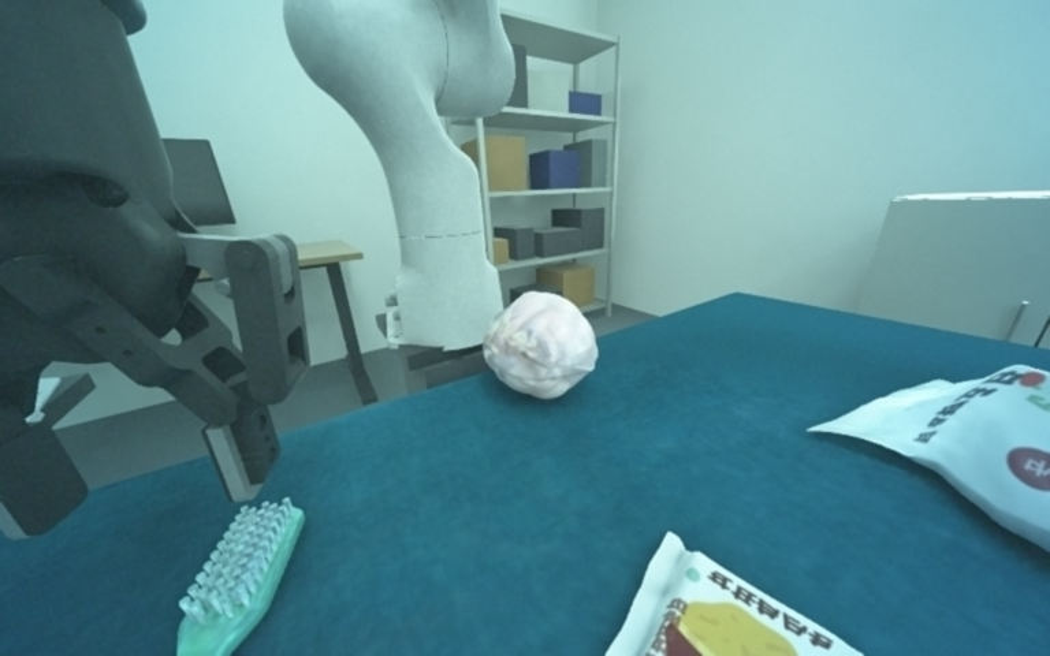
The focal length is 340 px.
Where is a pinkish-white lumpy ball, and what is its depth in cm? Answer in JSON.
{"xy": [535, 361], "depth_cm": 30.0}
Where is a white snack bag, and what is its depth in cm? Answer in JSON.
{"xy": [989, 454], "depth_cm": 20.9}
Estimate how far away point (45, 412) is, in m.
0.343
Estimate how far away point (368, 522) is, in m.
0.222
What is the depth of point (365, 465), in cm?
27.1
